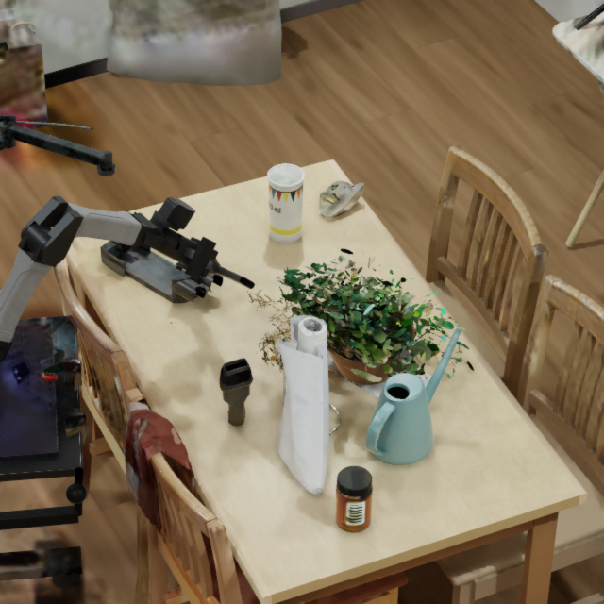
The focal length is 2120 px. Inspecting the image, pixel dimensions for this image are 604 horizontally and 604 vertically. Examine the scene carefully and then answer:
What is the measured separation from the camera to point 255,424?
4653 millimetres

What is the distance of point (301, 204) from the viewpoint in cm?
509.9

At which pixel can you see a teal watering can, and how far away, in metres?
[398, 398], 4.606 metres

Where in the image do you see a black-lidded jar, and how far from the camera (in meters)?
(357, 521), 4.377 meters

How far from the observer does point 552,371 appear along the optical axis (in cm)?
589.5

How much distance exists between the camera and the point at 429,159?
665.1cm

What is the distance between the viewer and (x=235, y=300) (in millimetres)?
4975

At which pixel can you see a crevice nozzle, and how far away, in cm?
(228, 274), 474.7 cm

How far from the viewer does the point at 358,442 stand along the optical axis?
4612 mm

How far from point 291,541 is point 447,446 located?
0.44 metres

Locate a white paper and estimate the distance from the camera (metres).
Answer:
[304,422], 4.468 metres

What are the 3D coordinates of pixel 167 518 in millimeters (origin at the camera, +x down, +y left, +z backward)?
(472, 293, -4626)

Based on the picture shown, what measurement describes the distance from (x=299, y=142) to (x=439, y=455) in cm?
231.5

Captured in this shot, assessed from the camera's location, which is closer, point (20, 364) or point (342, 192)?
point (20, 364)

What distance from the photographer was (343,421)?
4.66 meters

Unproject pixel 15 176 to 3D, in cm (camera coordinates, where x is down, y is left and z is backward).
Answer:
(-39.0, 88.7, -657.0)

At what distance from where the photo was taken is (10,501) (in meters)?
5.49

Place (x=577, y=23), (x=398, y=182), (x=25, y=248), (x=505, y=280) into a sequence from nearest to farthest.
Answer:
(x=25, y=248), (x=505, y=280), (x=577, y=23), (x=398, y=182)

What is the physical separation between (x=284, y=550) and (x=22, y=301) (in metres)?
0.77

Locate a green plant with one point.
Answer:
(363, 349)

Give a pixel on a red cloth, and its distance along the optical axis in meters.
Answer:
(160, 432), 4.449 meters

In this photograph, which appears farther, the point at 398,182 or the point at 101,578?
the point at 398,182

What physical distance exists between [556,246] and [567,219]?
0.14 metres
